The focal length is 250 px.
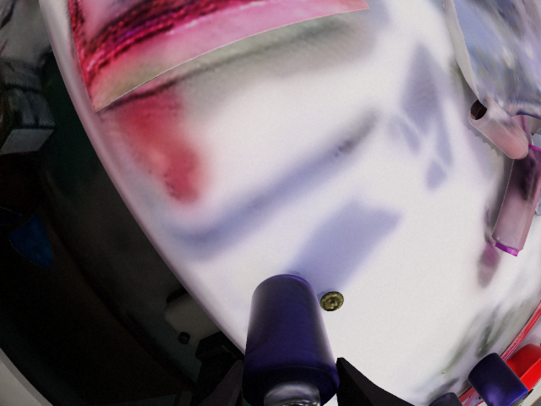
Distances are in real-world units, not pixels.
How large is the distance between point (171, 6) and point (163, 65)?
0.049 m

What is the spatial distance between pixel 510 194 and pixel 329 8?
0.689 ft

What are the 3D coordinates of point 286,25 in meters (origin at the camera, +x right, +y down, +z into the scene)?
(0.010, -0.118, 0.141)

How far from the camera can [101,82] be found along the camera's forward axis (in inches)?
5.76

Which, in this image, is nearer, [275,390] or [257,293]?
[275,390]

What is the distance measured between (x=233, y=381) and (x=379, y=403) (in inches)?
2.26

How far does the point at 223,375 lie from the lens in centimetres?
60.0

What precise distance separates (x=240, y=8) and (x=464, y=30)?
0.170m

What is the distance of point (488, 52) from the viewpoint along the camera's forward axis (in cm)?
11.7

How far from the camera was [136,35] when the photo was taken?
0.139m

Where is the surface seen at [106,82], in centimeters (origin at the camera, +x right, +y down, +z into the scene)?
(-12.2, -8.9, 14.6)

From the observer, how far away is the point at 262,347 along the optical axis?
0.356 feet

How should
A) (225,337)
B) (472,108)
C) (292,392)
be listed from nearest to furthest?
(292,392)
(472,108)
(225,337)

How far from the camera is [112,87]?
148mm

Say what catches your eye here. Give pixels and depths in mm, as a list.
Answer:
- red strip (534, 315): 201 mm
- dark blue cylinder (271, 369): 94 mm
- pale pink cylinder (509, 133): 128 mm
- metal button (332, 300): 180 mm

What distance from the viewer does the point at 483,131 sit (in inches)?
5.53

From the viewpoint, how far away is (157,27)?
0.139m

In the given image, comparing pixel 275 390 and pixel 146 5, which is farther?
pixel 146 5
